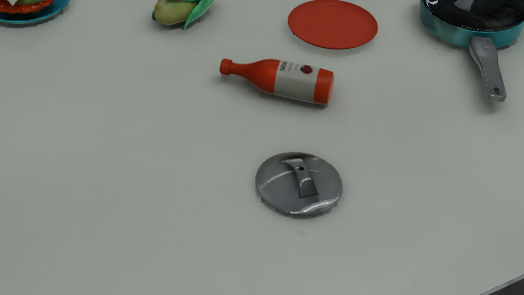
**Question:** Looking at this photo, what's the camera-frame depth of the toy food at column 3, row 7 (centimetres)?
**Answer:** About 89.7 cm

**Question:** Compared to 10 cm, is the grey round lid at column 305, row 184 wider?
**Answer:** No

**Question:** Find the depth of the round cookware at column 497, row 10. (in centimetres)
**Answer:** About 87.8 cm

